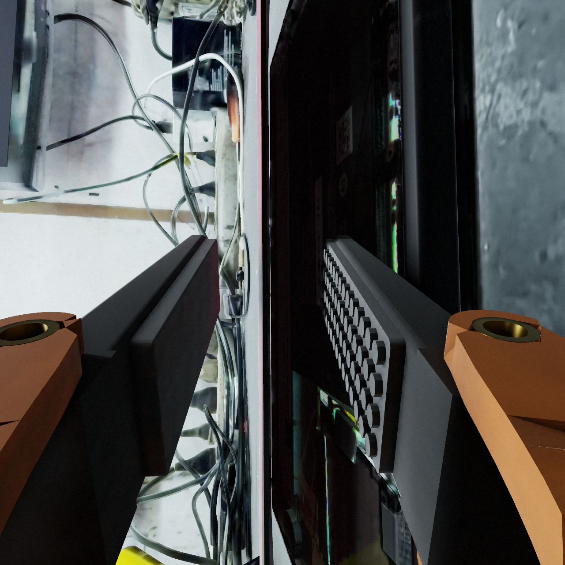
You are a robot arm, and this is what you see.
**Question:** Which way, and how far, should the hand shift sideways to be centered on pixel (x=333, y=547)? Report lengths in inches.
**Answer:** 0.9 in to the right, approximately.

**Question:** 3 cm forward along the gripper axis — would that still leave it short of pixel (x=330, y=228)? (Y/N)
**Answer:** Y.

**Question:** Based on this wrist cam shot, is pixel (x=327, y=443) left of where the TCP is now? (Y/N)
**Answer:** N.

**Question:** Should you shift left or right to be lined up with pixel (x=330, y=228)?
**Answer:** Right, that's it.

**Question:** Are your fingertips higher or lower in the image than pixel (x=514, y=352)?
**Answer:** The fingertips are higher in the image.

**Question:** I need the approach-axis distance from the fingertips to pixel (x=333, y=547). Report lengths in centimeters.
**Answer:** I'd say 1.6 cm.

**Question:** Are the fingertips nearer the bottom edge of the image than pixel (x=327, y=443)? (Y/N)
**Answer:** N.

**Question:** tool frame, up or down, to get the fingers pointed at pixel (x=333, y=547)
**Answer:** You'd move down.

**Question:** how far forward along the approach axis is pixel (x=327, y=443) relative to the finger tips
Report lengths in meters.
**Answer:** Around 0.035 m forward.

